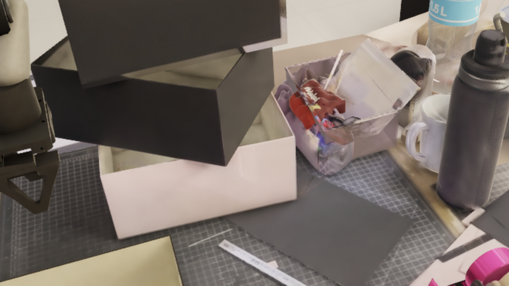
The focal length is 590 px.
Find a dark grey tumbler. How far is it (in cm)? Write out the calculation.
Pixel: (484, 108)
Opposite edges: (443, 138), (500, 147)
Size in pixels = sqrt((500 - 443)**2 + (147 - 138)**2) = 58 px
True size ~ 7.3 cm
Distance from the camera = focal length * true size / size in pixels = 590 * 7.3 / 58 = 74.3 cm
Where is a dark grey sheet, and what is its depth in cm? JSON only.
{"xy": [353, 225], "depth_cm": 80.9}
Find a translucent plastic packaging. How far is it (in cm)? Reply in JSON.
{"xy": [360, 91], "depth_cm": 99.5}
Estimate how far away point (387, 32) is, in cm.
127.4
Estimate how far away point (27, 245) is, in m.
0.80
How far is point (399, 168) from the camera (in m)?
0.91
